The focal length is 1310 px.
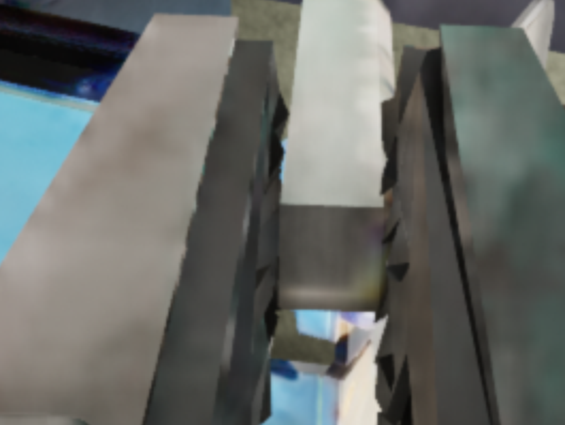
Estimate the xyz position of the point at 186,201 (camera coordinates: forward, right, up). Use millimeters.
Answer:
(51, -4, 0)

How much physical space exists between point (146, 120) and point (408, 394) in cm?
1.8

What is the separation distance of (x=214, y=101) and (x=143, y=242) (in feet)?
0.042

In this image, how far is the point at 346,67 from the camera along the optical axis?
0.256 ft

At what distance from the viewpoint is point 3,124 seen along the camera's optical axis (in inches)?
32.46

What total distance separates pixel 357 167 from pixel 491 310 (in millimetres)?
23

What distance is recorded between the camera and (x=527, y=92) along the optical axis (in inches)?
2.39

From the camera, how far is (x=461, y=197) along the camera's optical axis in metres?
0.054

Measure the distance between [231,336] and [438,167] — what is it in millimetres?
13

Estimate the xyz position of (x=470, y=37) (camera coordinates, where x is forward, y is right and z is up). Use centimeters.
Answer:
(6.7, 1.0, 0.9)

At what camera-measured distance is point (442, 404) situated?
4.1 centimetres

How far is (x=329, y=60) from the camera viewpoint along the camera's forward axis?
7.9cm

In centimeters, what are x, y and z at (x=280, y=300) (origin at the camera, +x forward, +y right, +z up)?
(6.6, 0.0, -0.4)

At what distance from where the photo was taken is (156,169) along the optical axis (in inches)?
2.10

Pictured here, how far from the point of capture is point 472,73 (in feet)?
0.205

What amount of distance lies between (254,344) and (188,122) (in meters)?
0.010

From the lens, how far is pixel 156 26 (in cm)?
6.7
